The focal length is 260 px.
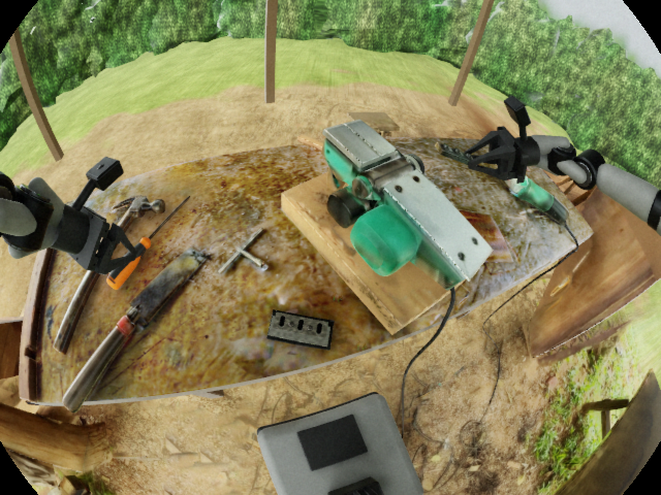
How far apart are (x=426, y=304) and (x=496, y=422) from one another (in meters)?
1.167

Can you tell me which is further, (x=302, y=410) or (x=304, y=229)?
(x=302, y=410)

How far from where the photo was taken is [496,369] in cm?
107.3

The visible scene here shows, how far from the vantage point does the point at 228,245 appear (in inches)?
16.54

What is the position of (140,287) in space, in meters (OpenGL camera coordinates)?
(-0.311, -0.065, -0.352)

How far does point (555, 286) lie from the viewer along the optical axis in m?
1.010

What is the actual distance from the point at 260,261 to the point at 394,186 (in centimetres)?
22.6

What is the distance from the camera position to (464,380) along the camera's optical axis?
3.412 feet

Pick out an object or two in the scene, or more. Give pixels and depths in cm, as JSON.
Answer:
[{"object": "wide chisel", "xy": [164, 289], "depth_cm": 34.6}, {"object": "notched wooden batten", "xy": [39, 267], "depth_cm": 30.2}, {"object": "green electric planer", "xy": [423, 236], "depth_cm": 29.8}, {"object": "green angle grinder", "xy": [553, 205], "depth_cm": 56.1}]

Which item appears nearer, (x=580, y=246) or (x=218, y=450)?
(x=218, y=450)

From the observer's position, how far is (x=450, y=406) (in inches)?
37.88

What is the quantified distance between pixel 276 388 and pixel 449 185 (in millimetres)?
966

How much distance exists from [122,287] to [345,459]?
31.57 inches

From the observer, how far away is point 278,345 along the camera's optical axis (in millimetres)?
337

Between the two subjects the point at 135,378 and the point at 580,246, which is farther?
the point at 580,246

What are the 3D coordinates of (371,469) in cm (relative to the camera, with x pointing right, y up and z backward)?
(13.5, -73.5, -64.7)

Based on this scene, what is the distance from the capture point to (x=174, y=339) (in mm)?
316

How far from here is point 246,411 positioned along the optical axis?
2.891ft
